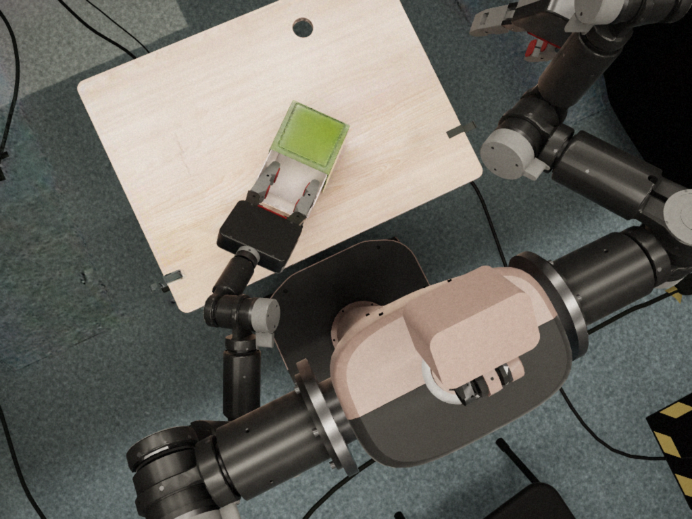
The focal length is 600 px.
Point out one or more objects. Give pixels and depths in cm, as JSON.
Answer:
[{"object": "green storage box", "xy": [324, 146], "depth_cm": 131.0}]

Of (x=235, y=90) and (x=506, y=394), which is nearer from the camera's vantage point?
(x=506, y=394)

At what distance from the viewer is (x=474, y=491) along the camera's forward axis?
6.595ft

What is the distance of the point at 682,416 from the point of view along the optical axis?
2.084 meters

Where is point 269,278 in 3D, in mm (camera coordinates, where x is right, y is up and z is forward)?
(-258, -65, 2013)

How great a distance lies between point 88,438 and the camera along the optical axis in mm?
1919

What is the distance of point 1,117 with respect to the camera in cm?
198.3

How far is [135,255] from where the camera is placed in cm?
198.2

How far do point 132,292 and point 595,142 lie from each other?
1567 millimetres

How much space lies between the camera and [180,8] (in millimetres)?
2066

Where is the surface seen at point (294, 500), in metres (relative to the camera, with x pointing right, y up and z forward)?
(-0.167, -0.789, 1.958)

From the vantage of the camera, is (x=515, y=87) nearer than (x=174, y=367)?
No

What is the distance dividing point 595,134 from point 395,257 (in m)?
0.945

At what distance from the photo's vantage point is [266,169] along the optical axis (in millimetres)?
1320

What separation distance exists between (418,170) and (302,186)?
0.287 m

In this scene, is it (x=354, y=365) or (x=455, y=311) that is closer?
(x=455, y=311)

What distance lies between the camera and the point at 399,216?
81.47 inches

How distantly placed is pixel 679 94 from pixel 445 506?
152.2 cm
